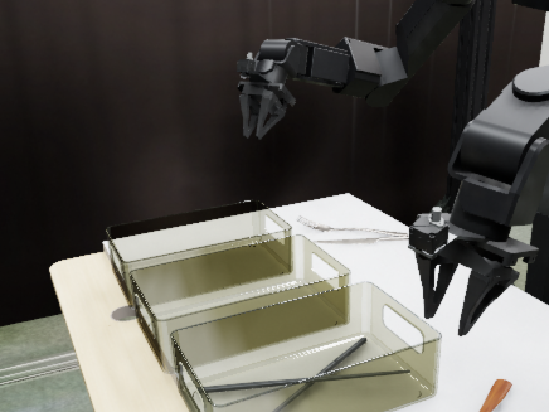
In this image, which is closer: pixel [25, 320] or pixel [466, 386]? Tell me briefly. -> Pixel [466, 386] is the nearer one.
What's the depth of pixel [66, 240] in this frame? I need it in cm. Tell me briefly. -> About 212 cm.
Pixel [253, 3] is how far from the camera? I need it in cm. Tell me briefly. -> Close to 213 cm.
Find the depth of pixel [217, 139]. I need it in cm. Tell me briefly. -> Pixel [217, 139] sits about 224 cm away.
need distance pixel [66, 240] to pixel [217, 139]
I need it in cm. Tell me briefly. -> Around 60 cm, point to point.
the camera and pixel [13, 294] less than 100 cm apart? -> Nope.
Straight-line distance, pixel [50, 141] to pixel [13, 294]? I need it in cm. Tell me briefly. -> Estimated: 52 cm.
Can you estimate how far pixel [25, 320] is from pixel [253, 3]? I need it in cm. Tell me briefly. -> I'd say 128 cm.
